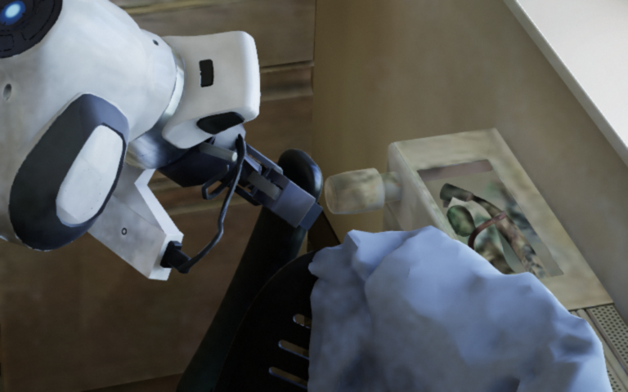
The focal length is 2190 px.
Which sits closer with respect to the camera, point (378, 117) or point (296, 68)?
point (296, 68)

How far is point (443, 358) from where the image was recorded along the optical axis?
155.3 centimetres

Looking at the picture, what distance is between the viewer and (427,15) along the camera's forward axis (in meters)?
2.49

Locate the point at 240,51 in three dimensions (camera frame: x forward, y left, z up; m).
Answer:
(1.541, 0.051, 0.101)

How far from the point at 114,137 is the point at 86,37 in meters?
0.07

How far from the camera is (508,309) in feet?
5.13

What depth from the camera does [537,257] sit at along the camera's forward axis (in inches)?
85.45

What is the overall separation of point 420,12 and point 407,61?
9.0 cm

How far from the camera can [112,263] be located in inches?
103.14

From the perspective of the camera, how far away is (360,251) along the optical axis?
64.45 inches

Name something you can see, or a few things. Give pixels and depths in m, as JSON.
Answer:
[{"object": "radiator thermostat", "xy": [347, 197], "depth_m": 2.220}]

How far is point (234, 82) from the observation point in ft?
5.02

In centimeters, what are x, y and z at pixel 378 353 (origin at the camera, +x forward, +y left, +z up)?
(160.4, -4.7, -11.5)

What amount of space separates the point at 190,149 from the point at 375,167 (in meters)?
1.21

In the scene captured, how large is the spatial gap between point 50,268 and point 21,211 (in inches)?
45.45

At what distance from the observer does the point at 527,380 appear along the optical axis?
151.6cm

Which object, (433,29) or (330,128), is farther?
(330,128)

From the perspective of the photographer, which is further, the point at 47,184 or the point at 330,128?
the point at 330,128
